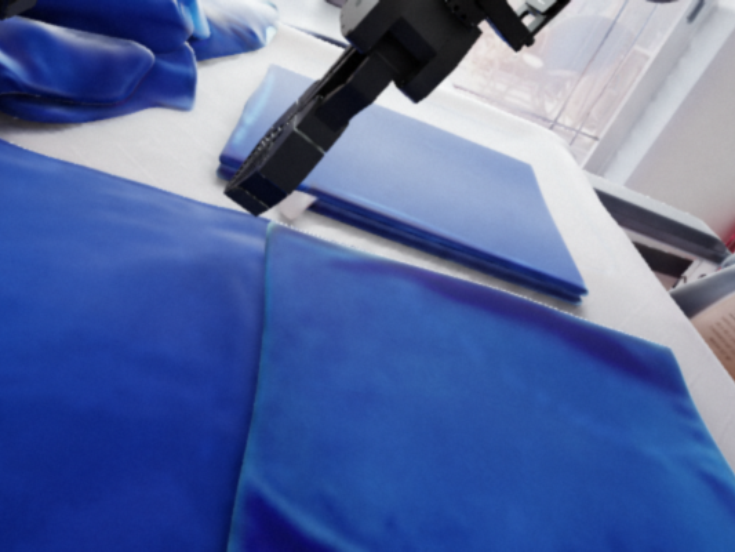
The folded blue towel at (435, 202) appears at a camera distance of 567 mm.
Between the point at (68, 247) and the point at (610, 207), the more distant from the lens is the point at (610, 207).
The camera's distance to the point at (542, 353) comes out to 432 mm.
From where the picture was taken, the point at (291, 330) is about 351 mm away.
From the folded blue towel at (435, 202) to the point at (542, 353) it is 195 mm.
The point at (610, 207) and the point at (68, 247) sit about 884 mm from each other.
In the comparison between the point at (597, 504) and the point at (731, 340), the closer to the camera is the point at (597, 504).
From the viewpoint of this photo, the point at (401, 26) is 309 mm away.
